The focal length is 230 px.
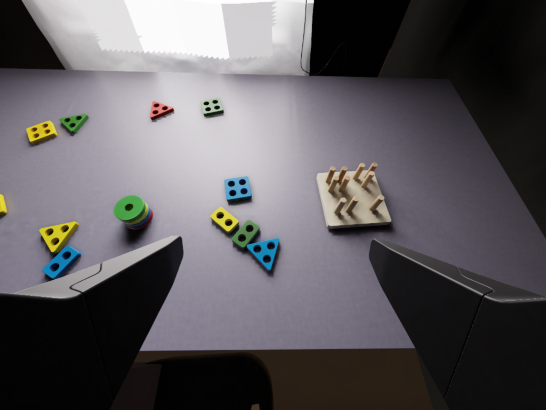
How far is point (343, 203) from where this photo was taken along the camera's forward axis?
1.188 feet

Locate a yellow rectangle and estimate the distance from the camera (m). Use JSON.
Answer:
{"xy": [228, 218], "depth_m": 0.387}

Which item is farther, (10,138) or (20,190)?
(10,138)

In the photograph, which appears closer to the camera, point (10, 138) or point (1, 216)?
point (1, 216)

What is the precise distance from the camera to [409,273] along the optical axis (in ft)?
0.268

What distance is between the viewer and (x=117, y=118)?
0.504 metres

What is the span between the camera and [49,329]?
1.86 inches

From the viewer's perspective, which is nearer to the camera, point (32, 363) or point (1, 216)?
point (32, 363)

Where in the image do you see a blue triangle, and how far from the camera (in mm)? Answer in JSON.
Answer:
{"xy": [266, 252], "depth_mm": 361}

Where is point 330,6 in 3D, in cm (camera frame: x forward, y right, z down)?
(128.1, 31.8, -108.9)

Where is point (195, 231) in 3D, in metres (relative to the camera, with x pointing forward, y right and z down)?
(0.383, -0.127, 0.044)

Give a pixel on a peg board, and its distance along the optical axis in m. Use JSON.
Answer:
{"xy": [353, 199], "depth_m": 0.363}

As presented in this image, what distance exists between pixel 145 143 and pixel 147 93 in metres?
0.162

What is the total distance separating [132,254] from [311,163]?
41.3 centimetres

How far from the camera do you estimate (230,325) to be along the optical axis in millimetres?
318

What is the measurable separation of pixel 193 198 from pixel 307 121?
296 millimetres

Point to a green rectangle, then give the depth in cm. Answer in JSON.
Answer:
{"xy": [256, 228], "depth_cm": 38.0}

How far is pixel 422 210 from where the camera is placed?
1.360ft

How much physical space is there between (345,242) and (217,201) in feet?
0.755

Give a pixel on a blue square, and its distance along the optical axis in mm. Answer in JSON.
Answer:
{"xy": [231, 189], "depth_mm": 414}

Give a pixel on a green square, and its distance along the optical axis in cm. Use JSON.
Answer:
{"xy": [208, 107], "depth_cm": 51.7}

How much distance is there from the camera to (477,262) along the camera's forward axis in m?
0.371

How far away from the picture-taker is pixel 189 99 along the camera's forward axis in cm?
54.0
